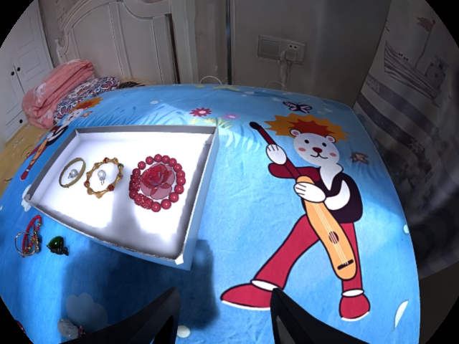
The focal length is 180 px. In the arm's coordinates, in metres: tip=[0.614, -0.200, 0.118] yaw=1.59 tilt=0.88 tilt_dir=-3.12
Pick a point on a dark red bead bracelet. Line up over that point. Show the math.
Dark red bead bracelet: at (143, 198)
Going straight down, the gripper lands at: (227, 298)
Offset right in the picture ≈ -0.094 m
Offset up in the picture ≈ 0.098 m
Picture right, in the arm's axes = (cos(yaw), sin(yaw)) = (cos(1.59), sin(1.59)) = (-0.019, 1.000)
Picture up, in the arm's axes = (-sin(yaw), cos(yaw)) = (-1.000, -0.019)
Move = offset right * picture right + offset up * picture up = -0.094 * (-0.019, 1.000) + 0.098 * (-1.000, -0.019) = (-0.096, -0.096) m
New position = tip + move = (0.614, -0.200) + (-0.096, -0.096) = (0.518, -0.296) m
Distance to move = sqrt((-0.096)^2 + (-0.096)^2) = 0.136 m
Lined up already (within 0.02 m)? 0.136 >= 0.02, so no
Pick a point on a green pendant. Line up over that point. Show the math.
Green pendant: at (57, 242)
Going straight down, the gripper lands at: (227, 298)
Offset right in the picture ≈ -0.216 m
Offset up in the picture ≈ 0.023 m
Picture right, in the arm's axes = (cos(yaw), sin(yaw)) = (cos(1.59), sin(1.59)) = (-0.019, 1.000)
Picture up, in the arm's axes = (-sin(yaw), cos(yaw)) = (-1.000, -0.019)
Move = offset right * picture right + offset up * picture up = -0.216 * (-0.019, 1.000) + 0.023 * (-1.000, -0.019) = (-0.019, -0.216) m
New position = tip + move = (0.614, -0.200) + (-0.019, -0.216) = (0.595, -0.416) m
Distance to move = sqrt((-0.019)^2 + (-0.216)^2) = 0.217 m
Lined up already (within 0.02 m)? 0.217 >= 0.02, so no
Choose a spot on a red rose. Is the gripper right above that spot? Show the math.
Red rose: at (161, 181)
Going straight down, the gripper lands at: (227, 298)
Offset right in the picture ≈ -0.081 m
Offset up in the picture ≈ 0.126 m
Picture right, in the arm's axes = (cos(yaw), sin(yaw)) = (cos(1.59), sin(1.59)) = (-0.019, 1.000)
Picture up, in the arm's axes = (-sin(yaw), cos(yaw)) = (-1.000, -0.019)
Move = offset right * picture right + offset up * picture up = -0.081 * (-0.019, 1.000) + 0.126 * (-1.000, -0.019) = (-0.124, -0.083) m
New position = tip + move = (0.614, -0.200) + (-0.124, -0.083) = (0.490, -0.283) m
Distance to move = sqrt((-0.124)^2 + (-0.083)^2) = 0.149 m
Lined up (within 0.02 m)? 0.149 >= 0.02, so no
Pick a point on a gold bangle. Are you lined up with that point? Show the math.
Gold bangle: at (72, 183)
Going straight down, the gripper lands at: (227, 298)
Offset right in the picture ≈ -0.245 m
Offset up in the picture ≈ 0.121 m
Picture right, in the arm's axes = (cos(yaw), sin(yaw)) = (cos(1.59), sin(1.59)) = (-0.019, 1.000)
Picture up, in the arm's axes = (-sin(yaw), cos(yaw)) = (-1.000, -0.019)
Move = offset right * picture right + offset up * picture up = -0.245 * (-0.019, 1.000) + 0.121 * (-1.000, -0.019) = (-0.116, -0.247) m
New position = tip + move = (0.614, -0.200) + (-0.116, -0.247) = (0.498, -0.447) m
Distance to move = sqrt((-0.116)^2 + (-0.247)^2) = 0.273 m
Lined up (within 0.02 m)? 0.273 >= 0.02, so no
